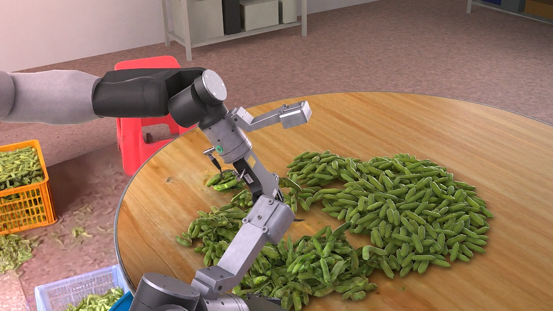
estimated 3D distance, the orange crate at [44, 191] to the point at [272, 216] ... 2.1 meters
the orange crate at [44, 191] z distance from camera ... 2.5 meters
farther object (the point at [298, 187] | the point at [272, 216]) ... the point at [298, 187]
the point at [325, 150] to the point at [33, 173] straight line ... 1.6 meters
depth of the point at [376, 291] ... 1.1 meters
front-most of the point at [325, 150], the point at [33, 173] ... the point at [325, 150]
